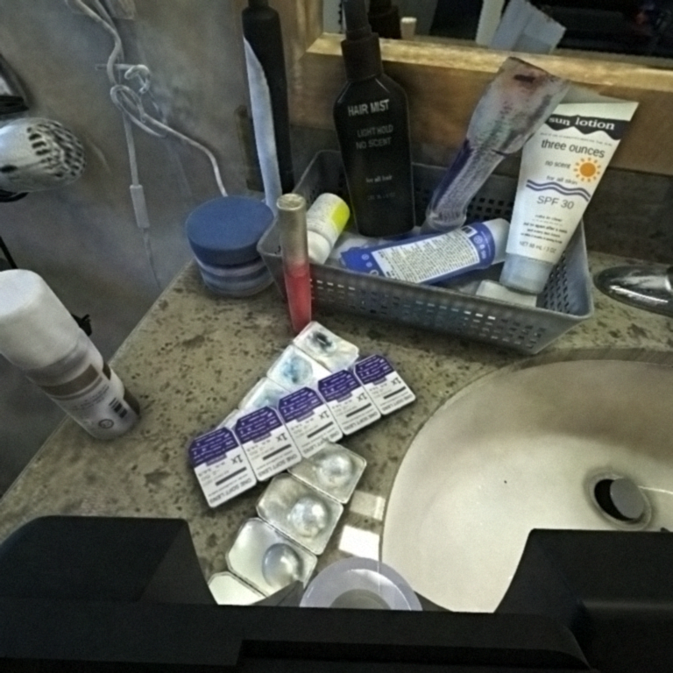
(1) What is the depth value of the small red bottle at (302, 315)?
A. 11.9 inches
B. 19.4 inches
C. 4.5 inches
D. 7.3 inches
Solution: A. 11.9 inches
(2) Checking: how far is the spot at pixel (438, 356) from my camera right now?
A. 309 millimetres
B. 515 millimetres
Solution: A. 309 millimetres
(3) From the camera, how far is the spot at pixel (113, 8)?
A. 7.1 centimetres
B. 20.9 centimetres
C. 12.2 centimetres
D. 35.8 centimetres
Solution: D. 35.8 centimetres
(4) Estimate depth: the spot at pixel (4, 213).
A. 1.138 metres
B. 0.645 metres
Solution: B. 0.645 metres
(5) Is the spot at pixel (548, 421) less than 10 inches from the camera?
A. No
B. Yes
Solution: A. No
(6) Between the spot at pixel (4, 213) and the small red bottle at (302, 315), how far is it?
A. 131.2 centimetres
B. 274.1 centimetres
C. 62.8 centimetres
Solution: C. 62.8 centimetres
